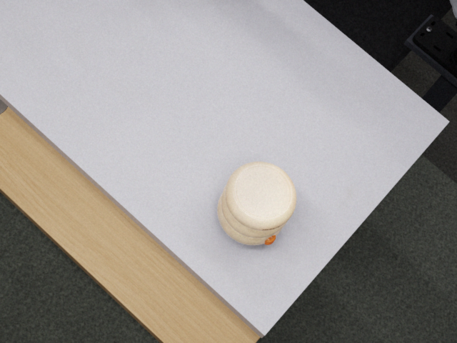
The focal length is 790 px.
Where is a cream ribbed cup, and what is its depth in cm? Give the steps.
Location: (253, 197)
Endpoints: (237, 242), (275, 165)
Apparent span = sqrt((275 - 237)**2 + (242 - 165)**2) = 86 px
Physical span ~ 12.7 cm
Depth = focal length * physical span / apparent span = 790 * 12.7 / 86 = 116.7 cm
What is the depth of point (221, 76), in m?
1.29
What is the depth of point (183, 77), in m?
1.27
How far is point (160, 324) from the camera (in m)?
1.13
